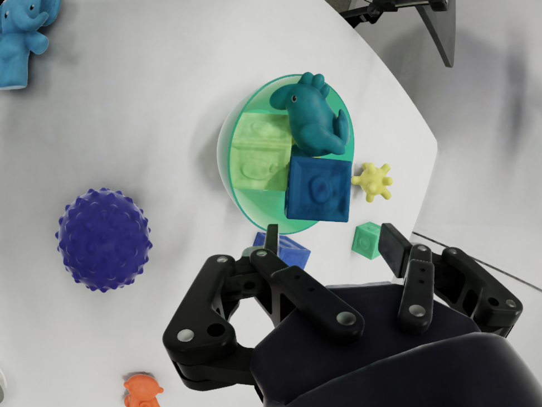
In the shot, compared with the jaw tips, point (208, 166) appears higher.
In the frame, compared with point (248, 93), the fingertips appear lower.
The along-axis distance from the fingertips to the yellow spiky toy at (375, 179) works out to 0.22 metres.
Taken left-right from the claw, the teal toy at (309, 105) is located 0.01 metres to the left.
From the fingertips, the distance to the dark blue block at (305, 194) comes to 0.05 metres.
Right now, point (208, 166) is 0.15 metres from the gripper tips.
